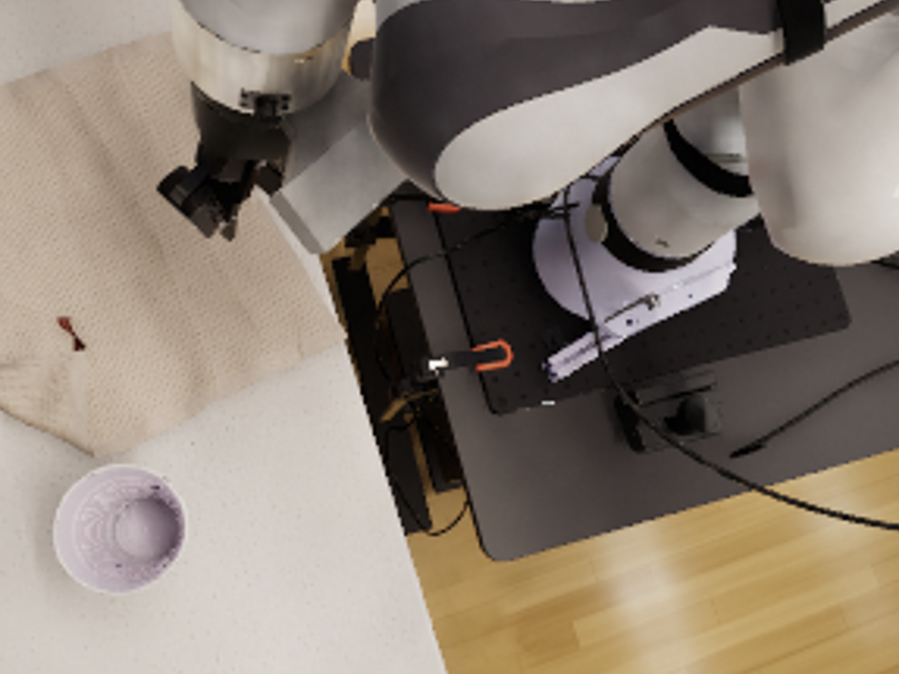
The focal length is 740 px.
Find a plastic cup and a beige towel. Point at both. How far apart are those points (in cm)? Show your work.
Plastic cup: pixel (129, 547), depth ~ 63.1 cm
Beige towel: pixel (83, 352), depth ~ 64.6 cm
Offset in the image plane ~ 17.3 cm
Depth offset = 64.6 - 63.1 = 1.5 cm
Straight-line distance = sqrt(offset in the image plane**2 + depth offset**2) = sqrt(17.3**2 + 1.5**2) = 17.4 cm
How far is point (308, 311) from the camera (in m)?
0.69
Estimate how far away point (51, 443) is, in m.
0.63
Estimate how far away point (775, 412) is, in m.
0.85
